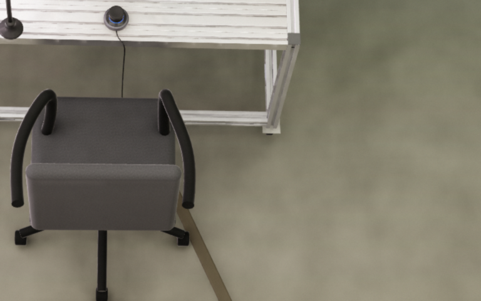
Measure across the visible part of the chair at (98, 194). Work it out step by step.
Actual size: about 54.6 cm
Opposite edges: (10, 195), (194, 194)
Size in the image = sqrt((194 - 10)^2 + (195 - 194)^2) = 184 px
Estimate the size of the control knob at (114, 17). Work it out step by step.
Actual size: about 8.0 cm
Opposite edges: (107, 10), (125, 28)
Size in the image = sqrt((125 - 107)^2 + (28 - 10)^2) = 25 px
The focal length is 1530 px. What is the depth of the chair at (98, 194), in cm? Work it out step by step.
Distance from the camera = focal length * actual size / size in the image = 1530 * 54.6 / 184 = 454.0 cm
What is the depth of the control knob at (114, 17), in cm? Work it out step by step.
Distance from the camera = focal length * actual size / size in the image = 1530 * 8.0 / 25 = 489.6 cm
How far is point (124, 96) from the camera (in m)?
5.454
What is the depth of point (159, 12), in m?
4.754
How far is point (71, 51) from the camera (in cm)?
550.3
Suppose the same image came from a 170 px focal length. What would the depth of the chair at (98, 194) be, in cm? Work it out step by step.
Distance from the camera = focal length * actual size / size in the image = 170 * 54.6 / 184 = 50.4 cm
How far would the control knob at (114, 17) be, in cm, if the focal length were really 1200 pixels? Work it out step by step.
Distance from the camera = focal length * actual size / size in the image = 1200 * 8.0 / 25 = 384.0 cm
